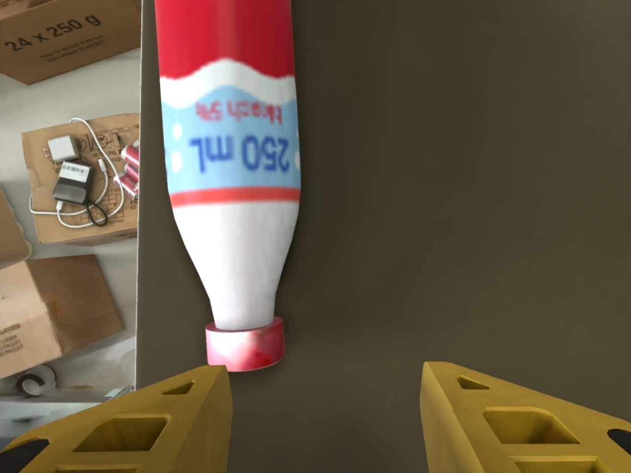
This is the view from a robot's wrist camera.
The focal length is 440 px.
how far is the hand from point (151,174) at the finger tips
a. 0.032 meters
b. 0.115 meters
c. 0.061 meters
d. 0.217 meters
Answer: b
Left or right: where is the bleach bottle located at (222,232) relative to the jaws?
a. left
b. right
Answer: a
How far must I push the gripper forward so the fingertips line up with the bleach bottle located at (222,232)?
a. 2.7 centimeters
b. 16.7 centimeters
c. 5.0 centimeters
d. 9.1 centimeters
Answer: c
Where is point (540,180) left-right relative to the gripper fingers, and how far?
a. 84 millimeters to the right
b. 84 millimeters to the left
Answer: a
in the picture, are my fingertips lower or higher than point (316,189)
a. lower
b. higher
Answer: a
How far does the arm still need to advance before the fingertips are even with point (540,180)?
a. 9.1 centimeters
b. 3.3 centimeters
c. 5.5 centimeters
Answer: a
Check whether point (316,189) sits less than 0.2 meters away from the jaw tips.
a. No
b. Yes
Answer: b
